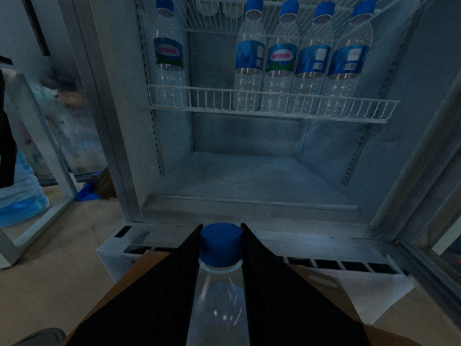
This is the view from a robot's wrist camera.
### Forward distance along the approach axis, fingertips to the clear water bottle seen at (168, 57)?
9.7 in

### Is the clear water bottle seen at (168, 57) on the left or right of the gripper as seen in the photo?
left

